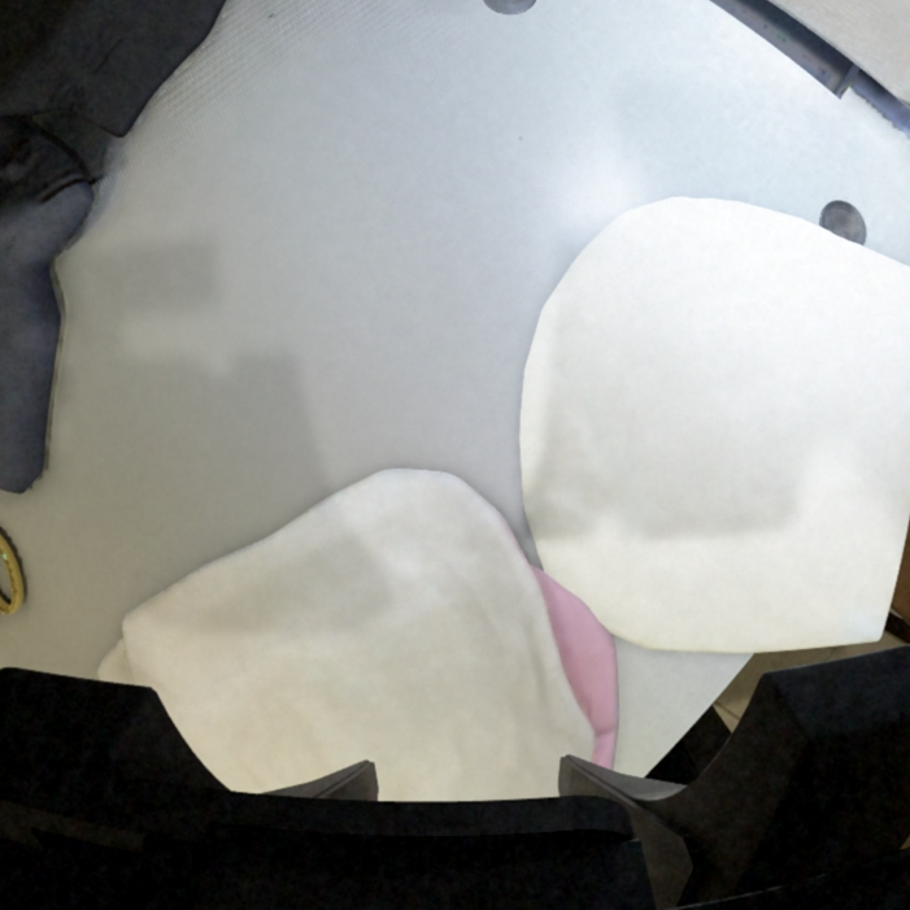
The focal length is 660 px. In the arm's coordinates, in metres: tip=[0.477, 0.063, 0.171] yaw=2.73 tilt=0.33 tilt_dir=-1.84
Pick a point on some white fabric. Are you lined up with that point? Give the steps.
White fabric: pixel (800, 382)
Going straight down, the gripper lands at: (478, 635)
Error right in the image ≈ 0.138 m
Error up in the image ≈ 0.095 m
Image right, in the arm's axes = (cos(yaw), sin(yaw)) = (cos(2.73), sin(2.73)) = (-0.916, 0.400)
Image up, in the arm's axes = (-sin(yaw), cos(yaw)) = (-0.400, -0.916)
Move = error right · image right + error up · image up = 0.138 · (-0.916, 0.400) + 0.095 · (-0.400, -0.916) = (-0.164, -0.032) m
Target = tip + move = (0.477, 0.063) + (-0.164, -0.032) = (0.313, 0.031) m
Length of the move = √((-0.164)² + (-0.032)²) = 0.167 m
Lined up (within 0.02 m)? 0.167 ≥ 0.02, so no
